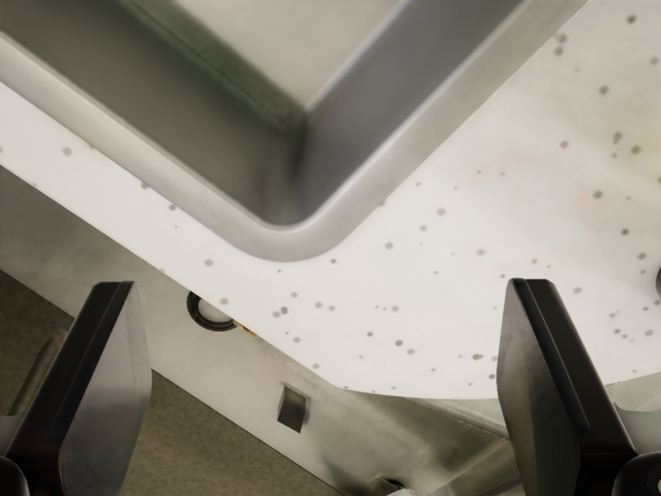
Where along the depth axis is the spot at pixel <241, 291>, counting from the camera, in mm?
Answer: 280 mm
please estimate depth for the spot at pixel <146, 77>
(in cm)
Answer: 27.1 cm
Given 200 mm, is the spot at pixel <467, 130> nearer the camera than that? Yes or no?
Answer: no
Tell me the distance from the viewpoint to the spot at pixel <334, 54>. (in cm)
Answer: 30.6 cm
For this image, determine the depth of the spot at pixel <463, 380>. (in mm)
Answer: 304 mm
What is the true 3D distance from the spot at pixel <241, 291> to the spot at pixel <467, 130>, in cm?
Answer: 10.1 cm
